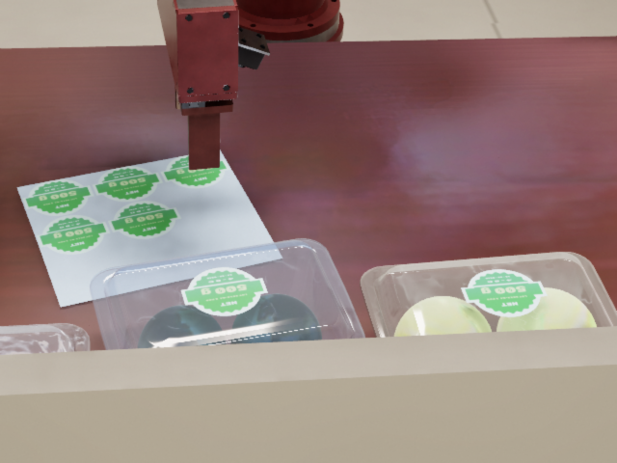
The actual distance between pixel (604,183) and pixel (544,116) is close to 0.4 feet.
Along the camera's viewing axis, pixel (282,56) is 4.3 feet out.
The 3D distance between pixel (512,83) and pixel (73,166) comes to 1.4 feet.
